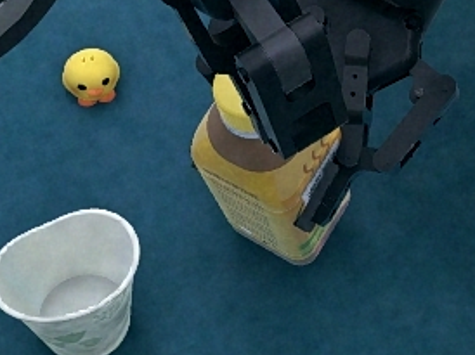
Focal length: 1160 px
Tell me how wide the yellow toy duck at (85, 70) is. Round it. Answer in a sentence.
Width-wise, the yellow toy duck at (85, 70) comes in at 4 centimeters.
